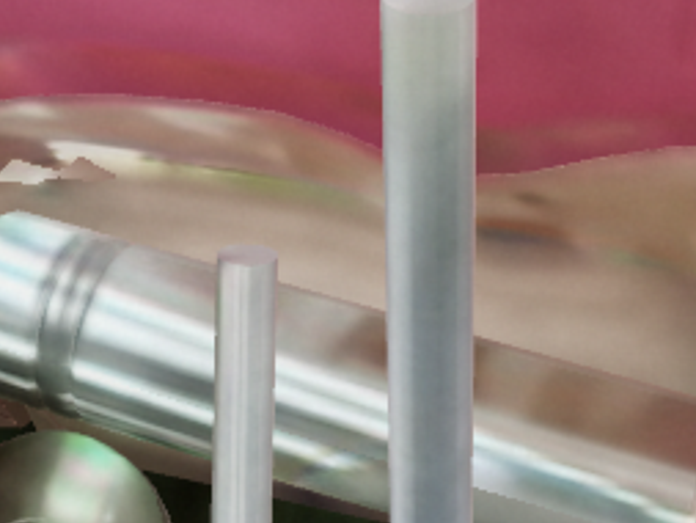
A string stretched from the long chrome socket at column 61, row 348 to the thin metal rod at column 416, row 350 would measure 138 mm.
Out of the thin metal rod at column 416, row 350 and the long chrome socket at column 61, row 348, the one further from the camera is the long chrome socket.
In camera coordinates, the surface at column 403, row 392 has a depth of 111 mm.
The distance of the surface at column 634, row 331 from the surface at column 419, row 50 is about 166 mm.
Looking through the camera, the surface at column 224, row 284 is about 151 mm away.
